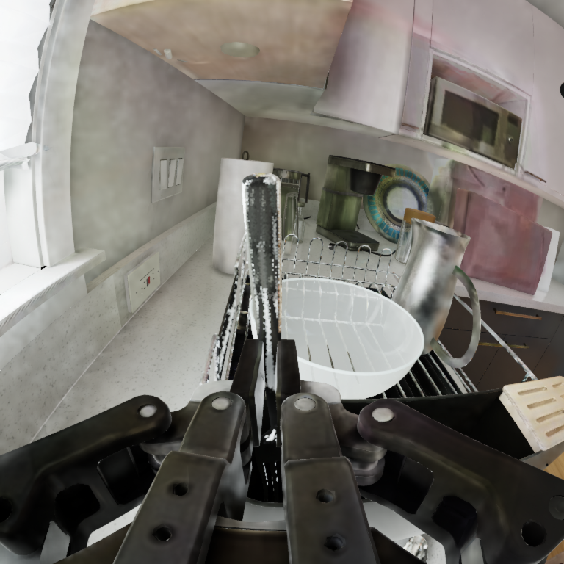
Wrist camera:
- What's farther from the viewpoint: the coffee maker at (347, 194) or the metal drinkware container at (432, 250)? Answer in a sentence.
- Looking at the coffee maker at (347, 194) and the metal drinkware container at (432, 250), the one further back is the coffee maker.
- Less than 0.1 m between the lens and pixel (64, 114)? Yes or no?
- no
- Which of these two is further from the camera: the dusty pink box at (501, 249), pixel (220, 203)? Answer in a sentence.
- Between the dusty pink box at (501, 249) and pixel (220, 203), the object deeper in the scene is the dusty pink box at (501, 249).
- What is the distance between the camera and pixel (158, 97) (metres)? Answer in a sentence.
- Pixel (158, 97) is at a depth of 0.453 m.
